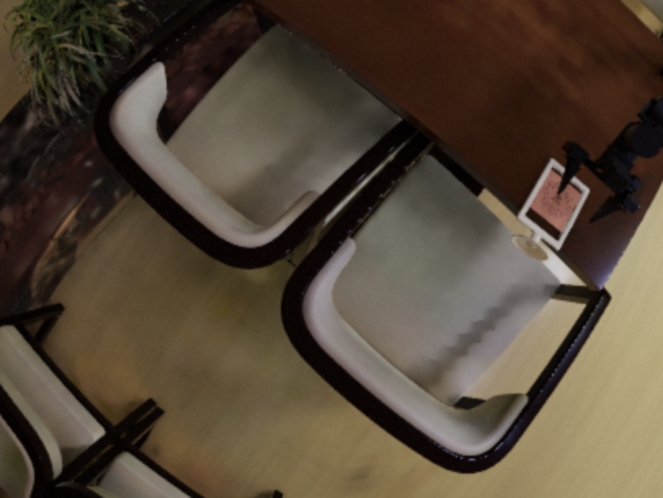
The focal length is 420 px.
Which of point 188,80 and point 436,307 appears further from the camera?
point 188,80

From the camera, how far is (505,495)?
143.9 cm

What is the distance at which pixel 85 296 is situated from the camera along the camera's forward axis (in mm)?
1520

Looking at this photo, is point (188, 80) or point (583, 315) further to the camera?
point (188, 80)

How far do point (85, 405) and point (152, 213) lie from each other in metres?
0.759

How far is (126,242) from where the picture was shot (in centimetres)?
154.5

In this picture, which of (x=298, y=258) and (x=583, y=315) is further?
(x=298, y=258)

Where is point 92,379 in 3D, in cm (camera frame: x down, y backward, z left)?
(50.5, -148.3, 100.7)

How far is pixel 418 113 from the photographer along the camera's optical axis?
2.678 feet

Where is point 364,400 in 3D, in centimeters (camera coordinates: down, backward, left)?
(29.3, -77.0, -6.0)

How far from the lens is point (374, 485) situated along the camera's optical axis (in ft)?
4.750

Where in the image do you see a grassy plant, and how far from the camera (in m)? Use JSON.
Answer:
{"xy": [87, 23], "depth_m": 1.108}

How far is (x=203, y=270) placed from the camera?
5.038ft

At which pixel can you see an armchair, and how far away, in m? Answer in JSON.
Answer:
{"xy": [262, 170], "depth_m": 1.161}

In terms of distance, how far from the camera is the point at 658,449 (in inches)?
57.18

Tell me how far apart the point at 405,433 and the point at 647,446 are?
65.20 inches

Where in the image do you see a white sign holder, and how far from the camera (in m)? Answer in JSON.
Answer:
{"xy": [562, 213], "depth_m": 0.786}

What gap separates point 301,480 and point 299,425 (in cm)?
23.5

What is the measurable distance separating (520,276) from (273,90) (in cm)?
90.9

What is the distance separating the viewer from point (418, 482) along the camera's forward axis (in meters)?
1.449
